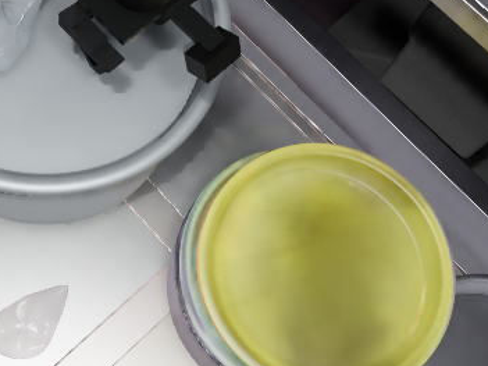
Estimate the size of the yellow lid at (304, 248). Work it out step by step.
Real span ≈ 25.4 cm
Endpoints: (232, 176), (421, 365)
Apparent span = √((421 − 232)² + (365 − 176)²) = 267 px
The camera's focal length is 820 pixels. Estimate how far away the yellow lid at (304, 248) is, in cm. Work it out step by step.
Distance = focal length × real span ÷ apparent span = 820 × 25.4 ÷ 267 = 78.0 cm
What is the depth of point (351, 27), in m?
1.578
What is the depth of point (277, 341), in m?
0.807
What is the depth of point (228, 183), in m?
0.858
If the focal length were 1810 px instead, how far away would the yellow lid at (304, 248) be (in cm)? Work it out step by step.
Distance = focal length × real span ÷ apparent span = 1810 × 25.4 ÷ 267 = 172.2 cm
